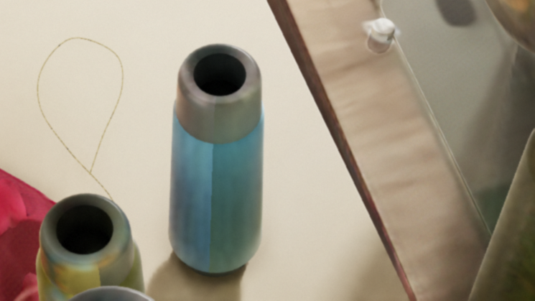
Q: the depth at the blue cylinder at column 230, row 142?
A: 25.5 inches
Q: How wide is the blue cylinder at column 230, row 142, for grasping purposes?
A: 1.6 inches
